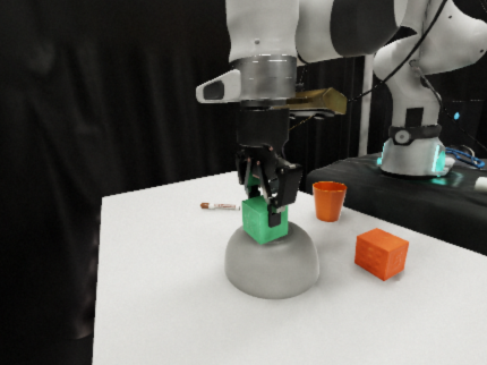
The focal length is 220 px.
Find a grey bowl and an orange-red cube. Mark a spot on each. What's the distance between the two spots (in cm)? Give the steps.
Grey bowl: at (293, 270), depth ≈ 32.8 cm
Orange-red cube: at (370, 252), depth ≈ 36.1 cm
Gap in the image plane ≈ 13.6 cm
Depth gap = 36.1 - 32.8 = 3.3 cm
Straight-line distance = sqrt(gap in the image plane^2 + depth gap^2) = sqrt(13.6^2 + 3.3^2) = 14.0 cm
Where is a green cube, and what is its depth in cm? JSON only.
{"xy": [251, 213], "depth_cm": 34.3}
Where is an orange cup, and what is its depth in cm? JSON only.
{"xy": [331, 205], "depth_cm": 52.4}
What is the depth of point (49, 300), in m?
1.01
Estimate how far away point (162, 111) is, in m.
1.08
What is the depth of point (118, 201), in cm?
77.6
